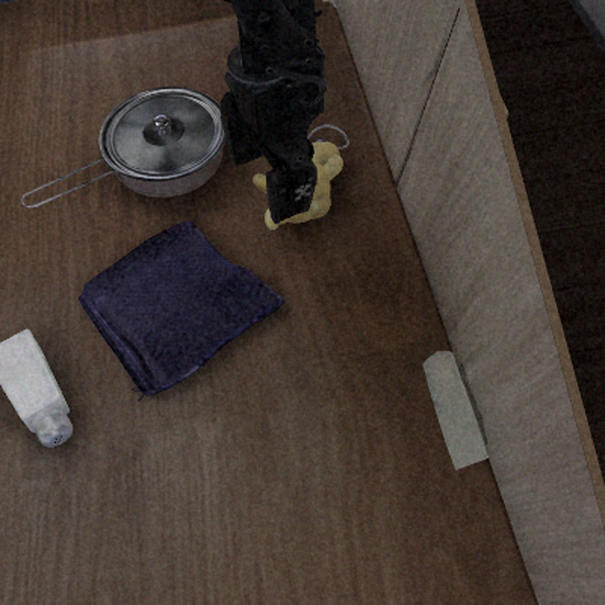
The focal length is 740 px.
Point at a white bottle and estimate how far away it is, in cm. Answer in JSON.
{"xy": [24, 378], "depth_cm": 46.9}
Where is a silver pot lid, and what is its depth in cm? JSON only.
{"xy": [185, 117], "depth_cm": 57.9}
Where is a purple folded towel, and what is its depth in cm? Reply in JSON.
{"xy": [150, 291], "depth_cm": 52.0}
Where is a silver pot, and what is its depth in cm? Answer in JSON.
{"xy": [192, 180], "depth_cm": 56.3}
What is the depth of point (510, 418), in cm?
39.6
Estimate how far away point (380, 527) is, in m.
0.426
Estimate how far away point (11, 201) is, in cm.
59.3
